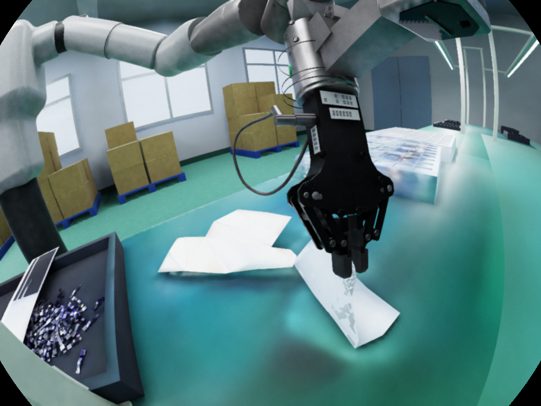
Where along the depth axis is the folded white paper near (x=246, y=243), counting from the camera? No need to be exact. Use a full sentence. From the look of it, the folded white paper near (x=246, y=243) is 29 centimeters from the camera.
Where along the depth axis is the point at (x=379, y=180), counting from the camera? No need to be exact. Use a full sentence. From the look of it, the point at (x=379, y=180) is 15 centimeters from the camera.
Where along the depth axis is the compartment tray near (x=427, y=191), counting from the camera? No need to be exact. Use a full sentence. From the look of it, the compartment tray near (x=427, y=191) is 35 centimeters from the camera.
Where along the depth axis is the long white strip near (x=40, y=271), counting from the camera? No need to be exact. Use a full sentence. From the look of it, the long white strip near (x=40, y=271) is 21 centimeters from the camera.
Where along the depth axis is the point at (x=241, y=301), counting from the camera? No need to be exact. Use a full sentence. From the look of it, the point at (x=241, y=301) is 22 centimeters from the camera.
Where along the depth axis is the point at (x=381, y=391), counting from the camera? No need to be exact. Use a full sentence. From the look of it, the point at (x=381, y=391) is 11 centimeters from the camera.
